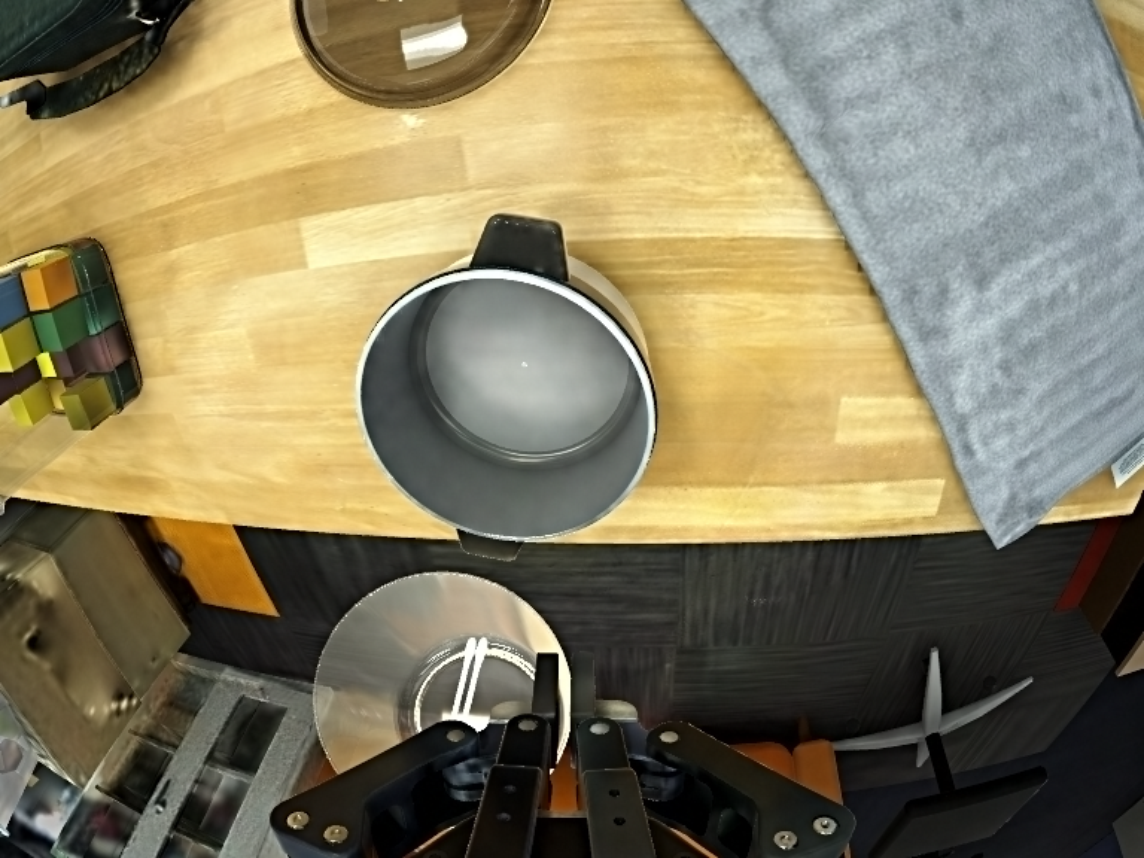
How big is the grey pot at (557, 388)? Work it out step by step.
Actual size ≈ 13.1 cm
Edge pixels: (402, 494), (625, 299)
Apparent size = sqrt((625 - 402)^2 + (494 - 299)^2) = 296 px
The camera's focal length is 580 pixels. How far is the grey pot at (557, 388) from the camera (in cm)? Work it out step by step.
Distance from the camera = focal length * actual size / apparent size = 580 * 13.1 / 296 = 25.7 cm
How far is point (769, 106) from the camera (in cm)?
20.2
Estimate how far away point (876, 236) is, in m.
0.221
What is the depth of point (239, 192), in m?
0.248
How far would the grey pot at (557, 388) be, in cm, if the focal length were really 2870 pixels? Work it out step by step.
Distance from the camera = focal length * actual size / apparent size = 2870 * 13.1 / 296 = 127.0 cm
